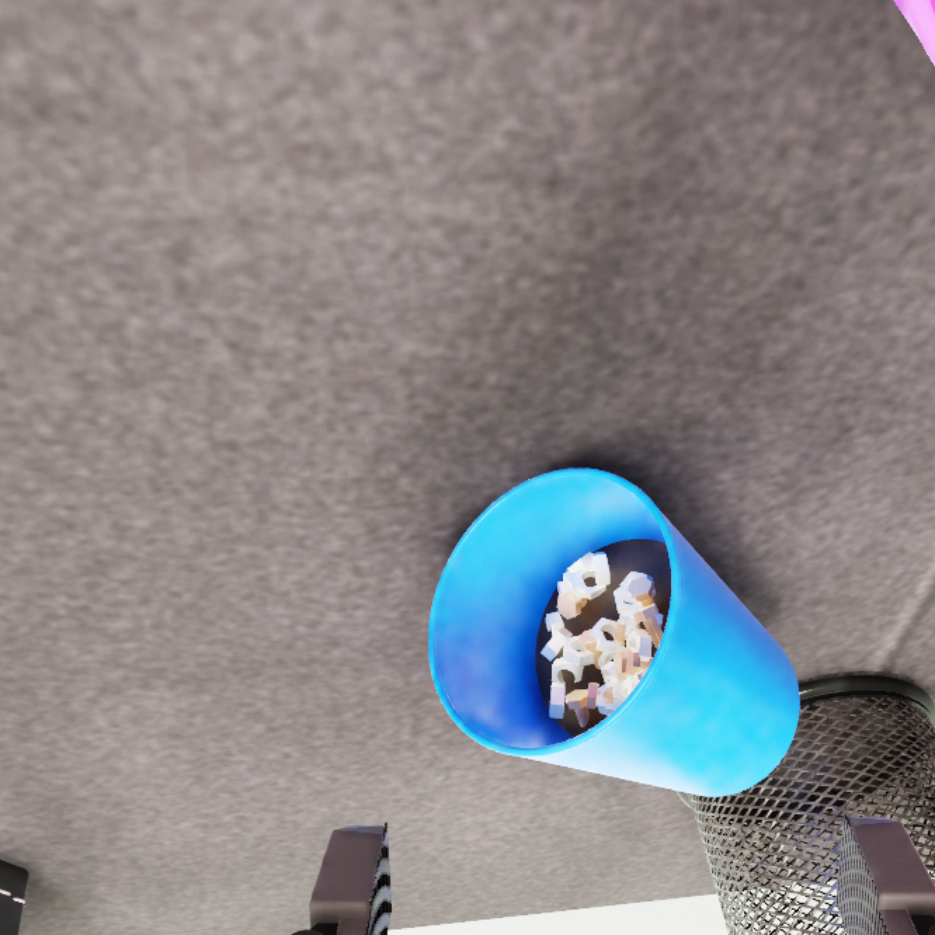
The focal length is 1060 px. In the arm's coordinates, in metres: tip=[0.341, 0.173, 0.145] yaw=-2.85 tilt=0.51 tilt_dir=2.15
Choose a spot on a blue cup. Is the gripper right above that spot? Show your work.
Blue cup: at (739, 723)
Going straight down, the gripper lands at: (528, 462)
Gap right in the picture ≈ 0.038 m
Gap up in the picture ≈ -0.042 m
Picture right, in the arm's axes = (cos(yaw), sin(yaw)) = (cos(-2.85), sin(-2.85)) = (-0.958, -0.287)
Picture up, in the arm's axes = (-sin(yaw), cos(yaw)) = (0.287, -0.958)
Move = gap right * picture right + gap up * picture up = 0.038 * (-0.958, -0.287) + (-0.042) * (0.287, -0.958) = (-0.048, 0.029) m
Target = tip + move = (0.341, 0.173) + (-0.048, 0.029) = (0.293, 0.202) m
Length of the move = sqrt((-0.048)^2 + 0.029^2) = 0.056 m
Lined up (within 0.02 m)? 0.056 >= 0.02, so no
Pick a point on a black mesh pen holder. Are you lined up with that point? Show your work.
Black mesh pen holder: at (904, 691)
Going straight down, the gripper lands at: (528, 462)
Gap right in the picture ≈ 0.111 m
Gap up in the picture ≈ -0.121 m
Picture right, in the arm's axes = (cos(yaw), sin(yaw)) = (cos(-2.85), sin(-2.85)) = (-0.958, -0.287)
Picture up, in the arm's axes = (-sin(yaw), cos(yaw)) = (0.287, -0.958)
Move = gap right * picture right + gap up * picture up = 0.111 * (-0.958, -0.287) + (-0.121) * (0.287, -0.958) = (-0.141, 0.084) m
Target = tip + move = (0.341, 0.173) + (-0.141, 0.084) = (0.200, 0.257) m
Length of the move = sqrt((-0.141)^2 + 0.084^2) = 0.164 m
Lined up (within 0.02 m)? 0.164 >= 0.02, so no
